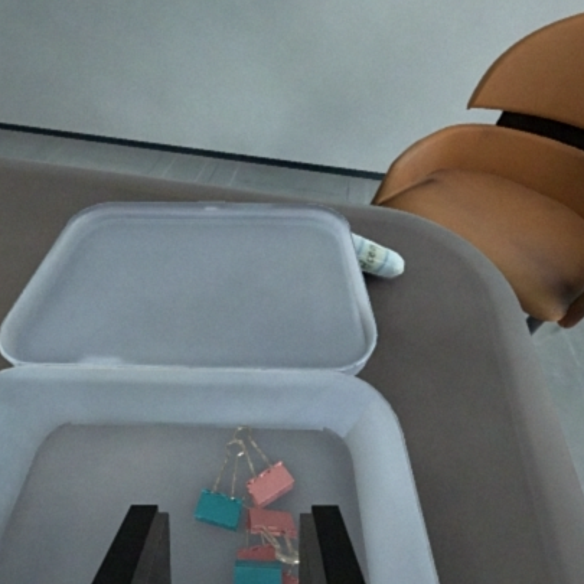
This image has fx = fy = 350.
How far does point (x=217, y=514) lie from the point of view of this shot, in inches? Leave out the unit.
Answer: 8.1
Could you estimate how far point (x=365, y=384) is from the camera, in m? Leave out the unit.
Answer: 0.189
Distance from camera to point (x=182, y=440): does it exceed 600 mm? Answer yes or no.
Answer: no
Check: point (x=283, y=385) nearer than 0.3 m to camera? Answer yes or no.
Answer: yes
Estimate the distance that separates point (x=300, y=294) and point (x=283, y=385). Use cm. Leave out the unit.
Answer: 6.9
